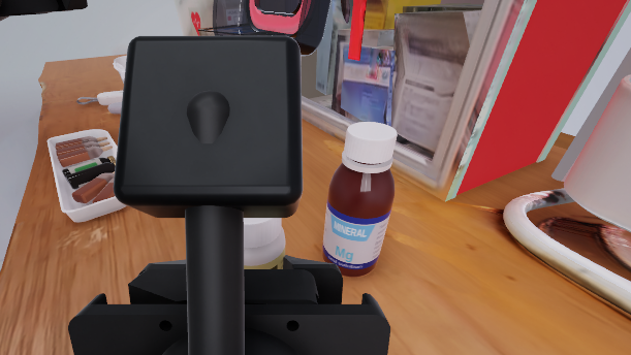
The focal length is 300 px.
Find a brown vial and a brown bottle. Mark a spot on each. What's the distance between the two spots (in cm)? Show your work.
Brown vial: at (74, 158), depth ≈ 38.0 cm
Brown bottle: at (370, 164), depth ≈ 18.3 cm
Gap in the image plane ≈ 31.7 cm
Depth gap = 38.0 − 18.3 = 19.7 cm
Distance = √(gap in the image plane² + depth gap²) = √(31.7² + 19.7²) = 37.3 cm
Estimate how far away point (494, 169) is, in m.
0.33
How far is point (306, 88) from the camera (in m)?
0.54
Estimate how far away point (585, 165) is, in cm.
22.7
